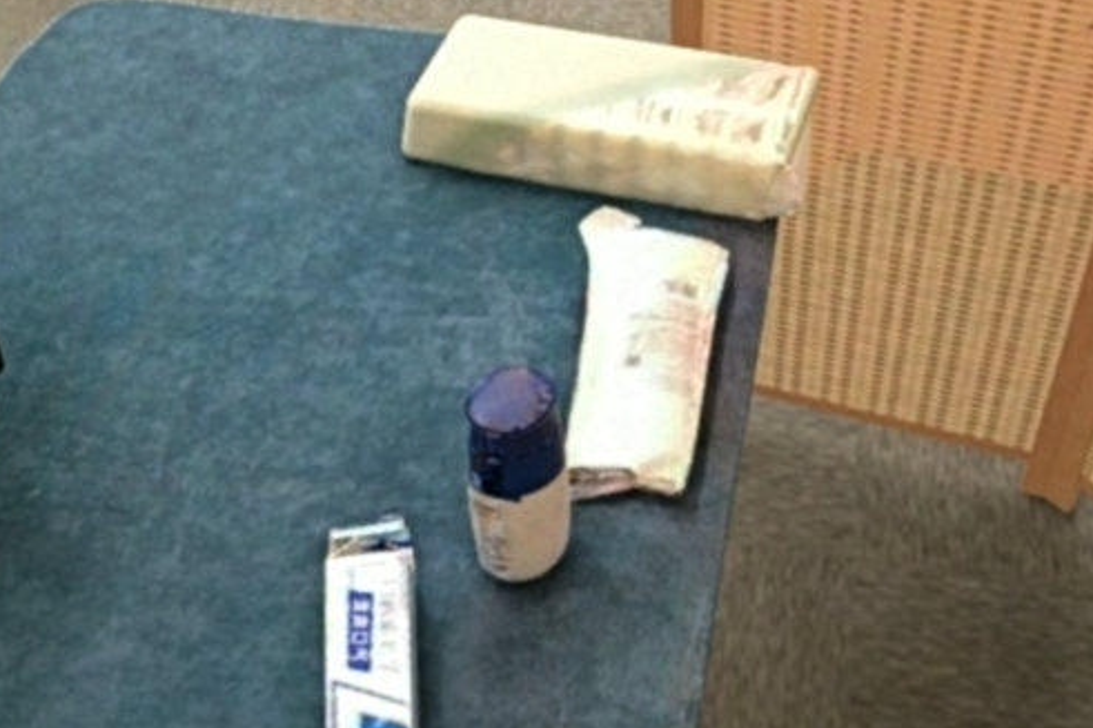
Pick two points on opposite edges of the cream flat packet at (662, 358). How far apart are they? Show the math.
Physical size ≈ 9.6 cm
Endpoints: (579, 353), (707, 361)
Size in pixels = √((707 - 579)² + (361 - 353)²) = 128 px
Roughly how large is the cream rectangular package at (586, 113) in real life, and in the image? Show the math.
Physical size ≈ 32.2 cm
Endpoints: (416, 87), (810, 148)
Size in pixels = √((810 - 416)² + (148 - 87)²) = 399 px
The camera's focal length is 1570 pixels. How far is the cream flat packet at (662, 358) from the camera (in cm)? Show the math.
Depth = focal length × physical size / size in pixels = 1570 × 9.6 / 128 = 117.8 cm
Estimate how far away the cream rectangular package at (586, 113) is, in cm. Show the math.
Depth = focal length × physical size / size in pixels = 1570 × 32.2 / 399 = 126.7 cm
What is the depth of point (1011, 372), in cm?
186.2
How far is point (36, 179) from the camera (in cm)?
132.5
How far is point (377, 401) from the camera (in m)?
1.155
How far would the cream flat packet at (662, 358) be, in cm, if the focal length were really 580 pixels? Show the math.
Depth = focal length × physical size / size in pixels = 580 × 9.6 / 128 = 43.5 cm
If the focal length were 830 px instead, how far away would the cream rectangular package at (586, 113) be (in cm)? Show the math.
Depth = focal length × physical size / size in pixels = 830 × 32.2 / 399 = 67.0 cm
